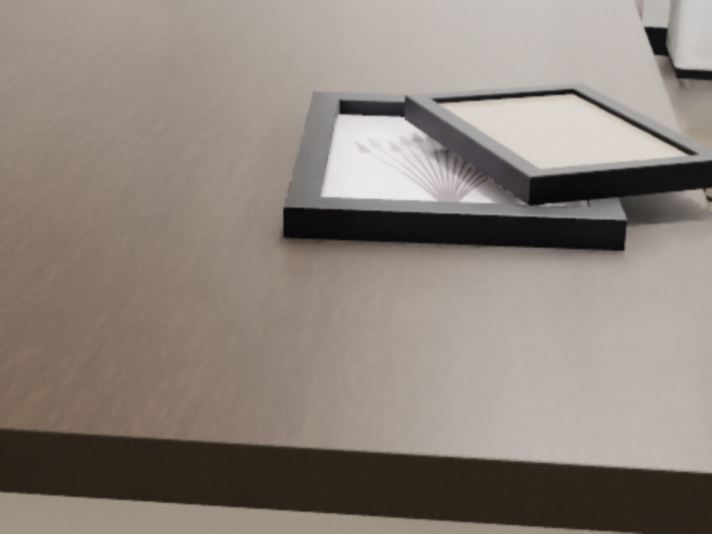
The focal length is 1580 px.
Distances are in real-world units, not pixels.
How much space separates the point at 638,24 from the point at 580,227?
19.96 inches

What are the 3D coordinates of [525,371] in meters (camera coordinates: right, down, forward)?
(0.063, 0.039, 0.585)

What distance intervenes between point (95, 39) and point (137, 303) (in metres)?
0.475

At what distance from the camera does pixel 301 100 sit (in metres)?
0.940

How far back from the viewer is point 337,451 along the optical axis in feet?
1.718

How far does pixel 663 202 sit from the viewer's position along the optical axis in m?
0.777

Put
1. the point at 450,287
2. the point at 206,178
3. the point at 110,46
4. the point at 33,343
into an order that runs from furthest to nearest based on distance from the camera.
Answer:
the point at 110,46
the point at 206,178
the point at 450,287
the point at 33,343

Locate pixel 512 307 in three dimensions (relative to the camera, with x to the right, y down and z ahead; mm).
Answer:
(64, 17, 643)

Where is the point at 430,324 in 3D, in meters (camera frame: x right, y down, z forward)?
(0.030, 0.023, 0.625)

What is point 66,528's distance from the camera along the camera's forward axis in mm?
568

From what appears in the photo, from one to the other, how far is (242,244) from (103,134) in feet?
0.619

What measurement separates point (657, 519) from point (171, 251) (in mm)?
266

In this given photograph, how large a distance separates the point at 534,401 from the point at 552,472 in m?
0.047

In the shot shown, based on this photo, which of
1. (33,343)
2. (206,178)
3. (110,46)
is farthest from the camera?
(110,46)

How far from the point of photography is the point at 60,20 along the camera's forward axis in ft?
3.697

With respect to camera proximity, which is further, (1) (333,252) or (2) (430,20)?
(2) (430,20)

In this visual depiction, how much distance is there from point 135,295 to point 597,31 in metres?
0.592

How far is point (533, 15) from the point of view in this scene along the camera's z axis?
3.906 ft

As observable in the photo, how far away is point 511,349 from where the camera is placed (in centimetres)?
60.4

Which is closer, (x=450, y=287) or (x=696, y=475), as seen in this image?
(x=696, y=475)

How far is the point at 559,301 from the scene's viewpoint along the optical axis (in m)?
0.651

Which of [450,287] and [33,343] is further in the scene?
[450,287]

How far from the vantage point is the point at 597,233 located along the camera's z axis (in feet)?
2.313
